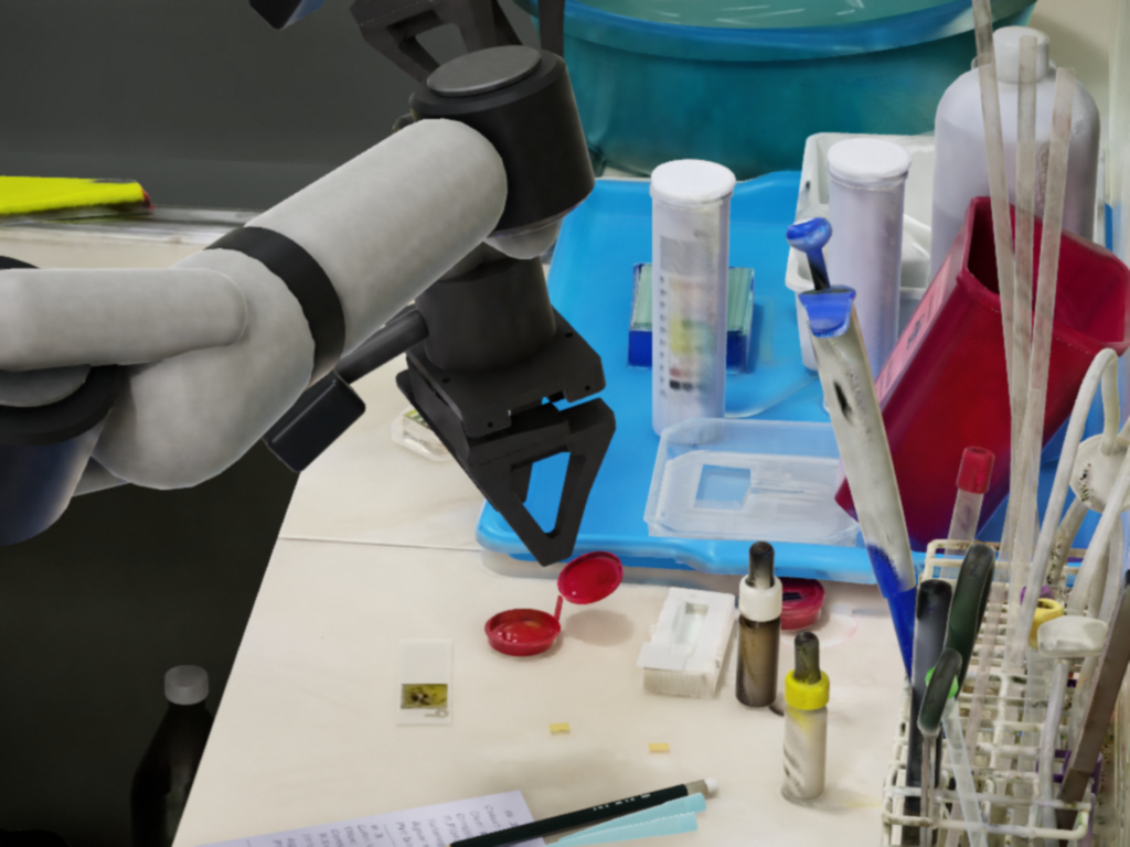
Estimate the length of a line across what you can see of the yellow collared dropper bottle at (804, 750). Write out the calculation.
Actual span ≈ 1.9 cm
Edge pixels: (783, 750), (826, 751)
Span in the image = √((826 − 783)² + (751 − 750)²) = 43 px
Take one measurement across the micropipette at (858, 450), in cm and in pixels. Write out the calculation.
Actual span ≈ 2.1 cm
Edge pixels: (840, 456), (888, 443)
Span in the image = √((888 − 840)² + (456 − 443)²) = 50 px
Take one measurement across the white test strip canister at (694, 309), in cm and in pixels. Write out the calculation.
Actual span ≈ 3.9 cm
Edge pixels: (652, 309), (727, 309)
Span in the image = 727 − 652 = 75 px
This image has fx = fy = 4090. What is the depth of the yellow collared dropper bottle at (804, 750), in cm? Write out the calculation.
Depth = focal length × actual span ÷ span in the image = 4090 × 1.9 ÷ 43 = 180.7 cm
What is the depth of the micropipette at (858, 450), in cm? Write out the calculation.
Depth = focal length × actual span ÷ span in the image = 4090 × 2.1 ÷ 50 = 171.8 cm
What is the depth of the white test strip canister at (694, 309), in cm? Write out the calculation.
Depth = focal length × actual span ÷ span in the image = 4090 × 3.9 ÷ 75 = 212.7 cm
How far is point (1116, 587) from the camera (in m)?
1.776
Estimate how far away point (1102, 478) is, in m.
1.789
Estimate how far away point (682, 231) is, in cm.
209.1
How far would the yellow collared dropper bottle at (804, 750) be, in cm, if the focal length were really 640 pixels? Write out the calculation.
Depth = focal length × actual span ÷ span in the image = 640 × 1.9 ÷ 43 = 28.3 cm
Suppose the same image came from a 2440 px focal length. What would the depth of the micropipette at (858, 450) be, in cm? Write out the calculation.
Depth = focal length × actual span ÷ span in the image = 2440 × 2.1 ÷ 50 = 102.5 cm
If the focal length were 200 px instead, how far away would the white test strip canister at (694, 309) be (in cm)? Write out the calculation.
Depth = focal length × actual span ÷ span in the image = 200 × 3.9 ÷ 75 = 10.4 cm
